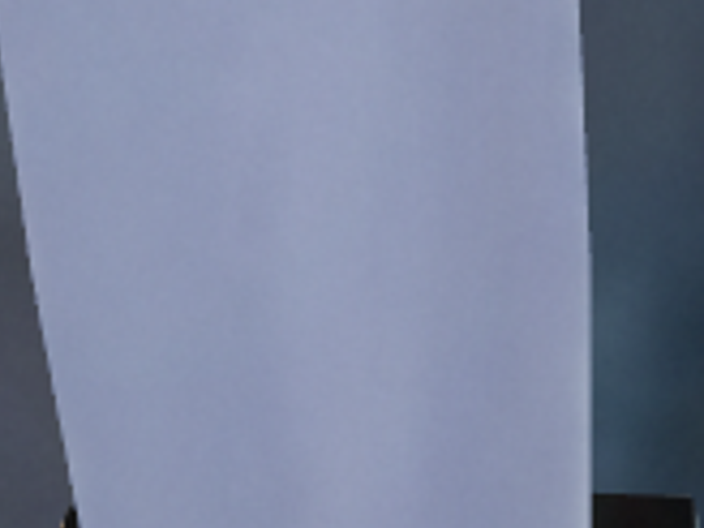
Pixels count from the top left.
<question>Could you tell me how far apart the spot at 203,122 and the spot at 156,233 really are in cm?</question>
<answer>The distance from the spot at 203,122 to the spot at 156,233 is 0.5 centimeters.</answer>
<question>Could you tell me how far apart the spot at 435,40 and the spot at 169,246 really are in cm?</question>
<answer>The distance from the spot at 435,40 to the spot at 169,246 is 1.3 centimeters.</answer>
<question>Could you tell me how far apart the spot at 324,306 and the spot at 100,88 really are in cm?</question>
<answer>The distance from the spot at 324,306 to the spot at 100,88 is 1.1 centimeters.</answer>
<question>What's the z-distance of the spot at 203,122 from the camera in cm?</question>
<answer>In camera coordinates, the spot at 203,122 has a depth of 9.0 centimeters.</answer>
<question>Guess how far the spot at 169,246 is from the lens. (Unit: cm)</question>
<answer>The spot at 169,246 appears at a camera distance of 9.3 centimeters.</answer>
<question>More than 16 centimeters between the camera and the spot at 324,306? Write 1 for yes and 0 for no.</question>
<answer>0</answer>
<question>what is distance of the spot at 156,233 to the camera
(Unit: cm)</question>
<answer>The z-distance from the camera to the spot at 156,233 is 9.3 centimeters.</answer>
